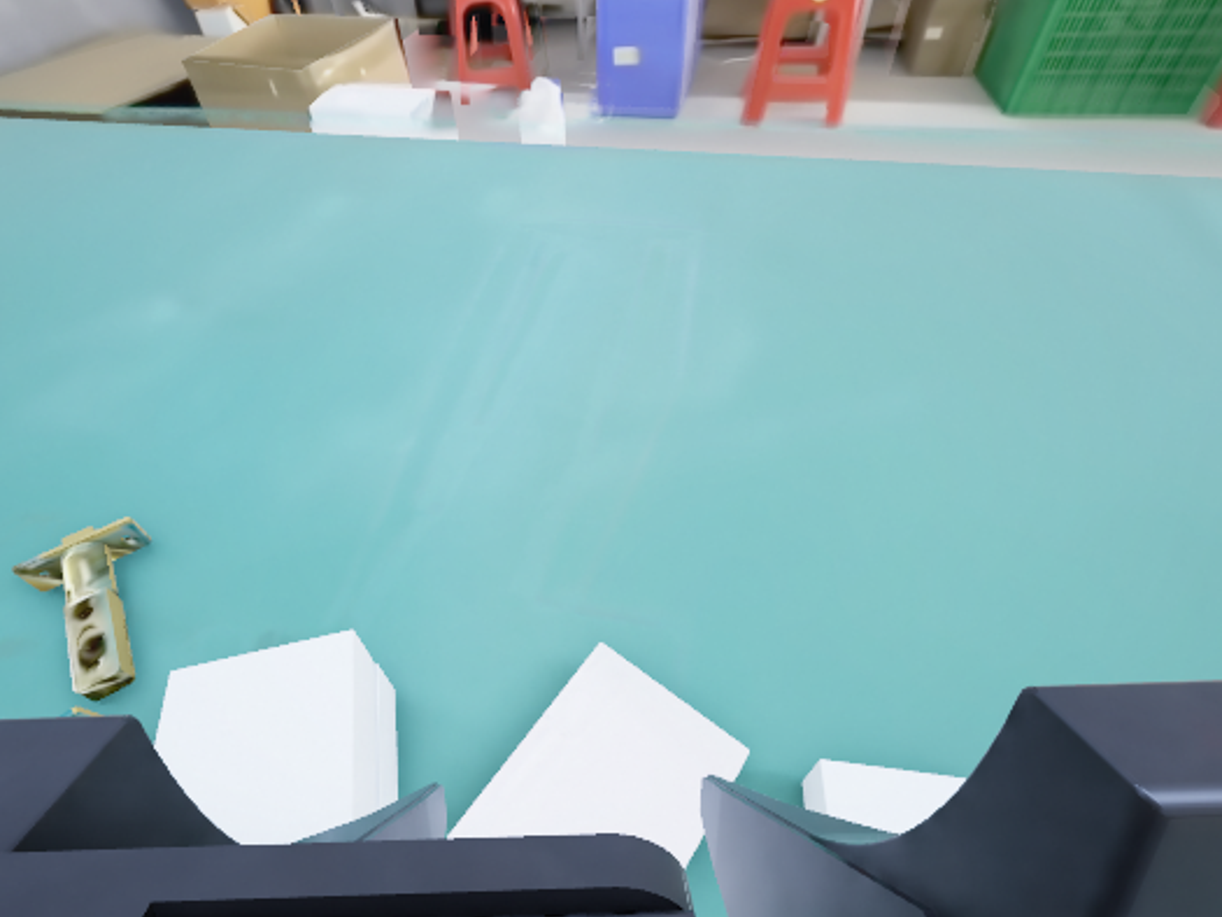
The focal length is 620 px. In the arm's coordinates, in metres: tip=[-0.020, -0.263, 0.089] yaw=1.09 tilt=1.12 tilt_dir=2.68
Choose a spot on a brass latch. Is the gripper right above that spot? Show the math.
Brass latch: at (91, 638)
Where the gripper would land: (584, 869)
Offset right in the picture ≈ -0.234 m
Offset up in the picture ≈ 0.102 m
Picture right, in the arm's axes = (cos(yaw), sin(yaw)) = (cos(1.09), sin(1.09)) = (0.462, 0.887)
Picture up, in the arm's axes = (-sin(yaw), cos(yaw)) = (-0.887, 0.462)
Move = offset right × picture right + offset up × picture up = -0.234 × (0.462, 0.887) + 0.102 × (-0.887, 0.462) = (-0.199, -0.160) m
Goal = tip + move = (-0.020, -0.263) + (-0.199, -0.160) = (-0.219, -0.423) m
Length of the move = √((-0.199)² + (-0.160)²) = 0.255 m
Lined up (within 0.02 m)? 0.255 ≥ 0.02, so no
